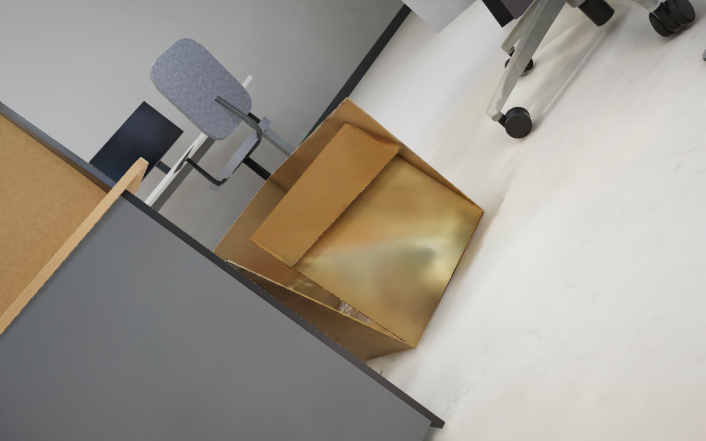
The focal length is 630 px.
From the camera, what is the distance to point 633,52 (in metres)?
1.251

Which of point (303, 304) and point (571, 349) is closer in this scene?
point (571, 349)

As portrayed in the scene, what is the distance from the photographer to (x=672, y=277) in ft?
2.431

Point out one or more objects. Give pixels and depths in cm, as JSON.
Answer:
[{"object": "open carton", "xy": [349, 181], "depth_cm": 124.5}, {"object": "office chair", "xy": [539, 9], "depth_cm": 139.8}]

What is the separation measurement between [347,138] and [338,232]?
0.697ft

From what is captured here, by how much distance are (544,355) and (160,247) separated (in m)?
0.527

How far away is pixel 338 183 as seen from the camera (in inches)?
48.82

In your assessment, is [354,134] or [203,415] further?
[354,134]

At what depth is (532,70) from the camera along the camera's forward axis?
1.710m

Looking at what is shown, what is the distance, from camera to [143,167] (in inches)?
32.28

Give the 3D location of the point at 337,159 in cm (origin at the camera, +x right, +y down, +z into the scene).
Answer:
(-3.1, -12.3, 127.4)

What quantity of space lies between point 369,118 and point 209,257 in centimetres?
57.3

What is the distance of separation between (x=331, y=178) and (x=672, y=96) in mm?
614

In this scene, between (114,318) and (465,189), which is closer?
(114,318)

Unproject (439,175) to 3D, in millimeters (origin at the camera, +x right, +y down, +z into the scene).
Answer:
(182, -95, 1322)

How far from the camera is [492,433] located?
825mm

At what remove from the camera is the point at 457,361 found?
1022 mm

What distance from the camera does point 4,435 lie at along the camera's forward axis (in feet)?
2.309
